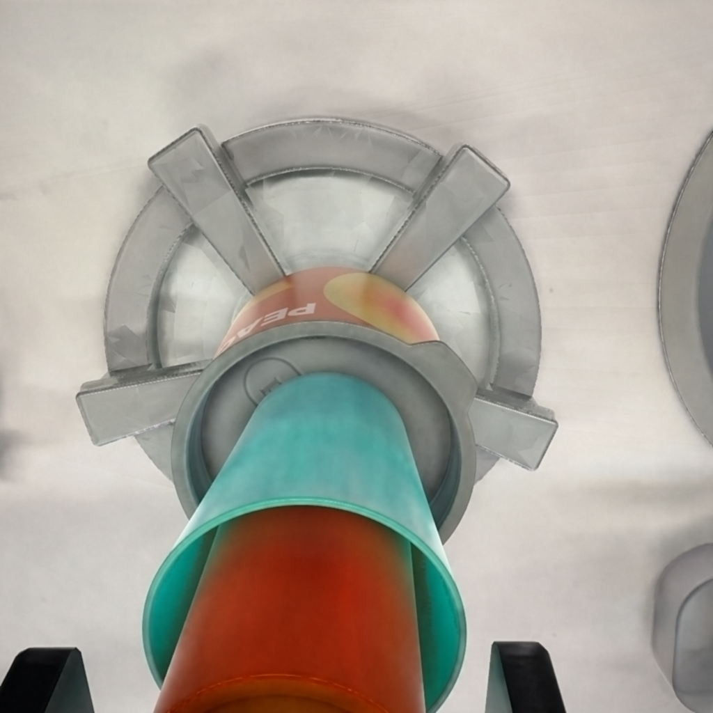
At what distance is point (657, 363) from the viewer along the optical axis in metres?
0.25

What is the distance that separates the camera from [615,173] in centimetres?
23.0

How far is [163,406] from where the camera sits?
224 mm

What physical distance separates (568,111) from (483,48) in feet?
0.10

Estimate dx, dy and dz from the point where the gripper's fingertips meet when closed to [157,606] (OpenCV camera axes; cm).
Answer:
(-2.1, -0.6, 1.2)

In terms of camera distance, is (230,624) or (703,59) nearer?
(230,624)

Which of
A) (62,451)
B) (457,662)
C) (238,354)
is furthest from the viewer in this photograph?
(62,451)

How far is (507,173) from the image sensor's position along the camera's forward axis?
0.754 ft

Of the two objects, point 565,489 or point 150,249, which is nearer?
point 150,249

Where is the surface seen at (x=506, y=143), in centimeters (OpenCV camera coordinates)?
(4.4, -6.2, 22.7)

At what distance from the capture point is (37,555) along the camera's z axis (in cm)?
26.7

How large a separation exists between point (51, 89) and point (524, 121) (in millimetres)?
136

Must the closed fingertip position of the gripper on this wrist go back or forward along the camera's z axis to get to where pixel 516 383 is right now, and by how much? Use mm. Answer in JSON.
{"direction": "forward", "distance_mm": 128}

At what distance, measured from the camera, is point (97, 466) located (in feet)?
0.84

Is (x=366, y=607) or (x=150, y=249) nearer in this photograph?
(x=366, y=607)

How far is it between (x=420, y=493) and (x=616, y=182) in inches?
5.37

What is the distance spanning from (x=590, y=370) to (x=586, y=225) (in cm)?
4.6

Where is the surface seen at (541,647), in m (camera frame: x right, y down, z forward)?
(0.023, 0.037, 0.099)

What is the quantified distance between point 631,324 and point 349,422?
5.23 inches

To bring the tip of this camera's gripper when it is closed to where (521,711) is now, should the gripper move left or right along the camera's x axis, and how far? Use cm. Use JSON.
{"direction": "right", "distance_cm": 2.8}

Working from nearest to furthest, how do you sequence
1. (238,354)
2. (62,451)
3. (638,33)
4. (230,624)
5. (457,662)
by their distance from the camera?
1. (230,624)
2. (457,662)
3. (238,354)
4. (638,33)
5. (62,451)

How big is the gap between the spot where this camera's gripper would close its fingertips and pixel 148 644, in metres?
0.02

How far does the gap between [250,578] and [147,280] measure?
0.467 feet

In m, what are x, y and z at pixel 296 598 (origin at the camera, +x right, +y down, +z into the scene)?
(-0.007, 0.030, 0.098)

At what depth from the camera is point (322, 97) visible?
0.22 meters

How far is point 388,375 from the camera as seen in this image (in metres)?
0.17

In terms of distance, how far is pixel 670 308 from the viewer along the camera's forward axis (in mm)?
238
